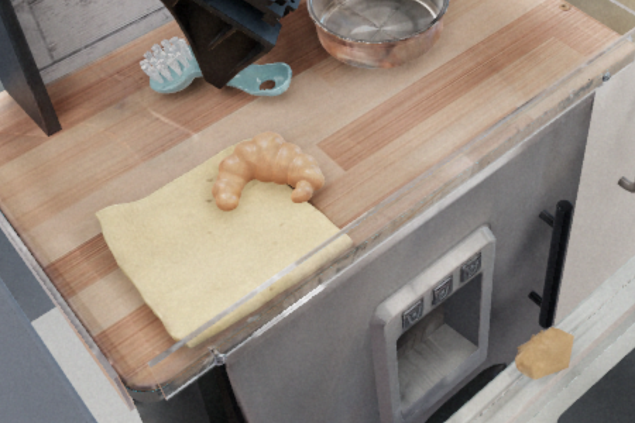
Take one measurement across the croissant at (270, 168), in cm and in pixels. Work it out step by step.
Physical size: about 5.8 cm
Opposite edges: (217, 175), (317, 163)
Size in the image = sqrt((317 - 217)^2 + (175 - 163)^2) = 101 px
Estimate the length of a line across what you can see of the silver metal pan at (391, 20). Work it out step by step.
Physical size: about 9.3 cm
Opposite edges: (307, 10), (445, 12)
Size in the image = sqrt((445 - 307)^2 + (12 - 10)^2) = 138 px
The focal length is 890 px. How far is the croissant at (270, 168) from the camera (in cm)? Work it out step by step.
Distance from the camera = focal length * physical size / size in the image = 890 * 5.8 / 101 = 51.1 cm
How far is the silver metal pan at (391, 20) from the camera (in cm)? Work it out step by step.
Distance from the camera = focal length * physical size / size in the image = 890 * 9.3 / 138 = 60.0 cm
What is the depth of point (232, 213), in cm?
51.3
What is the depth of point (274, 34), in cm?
52.0
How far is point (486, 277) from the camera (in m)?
0.683
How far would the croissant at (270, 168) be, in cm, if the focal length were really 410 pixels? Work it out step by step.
Distance from the camera = focal length * physical size / size in the image = 410 * 5.8 / 101 = 23.5 cm
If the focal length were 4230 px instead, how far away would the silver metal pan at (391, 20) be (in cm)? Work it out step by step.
Distance from the camera = focal length * physical size / size in the image = 4230 * 9.3 / 138 = 285.1 cm
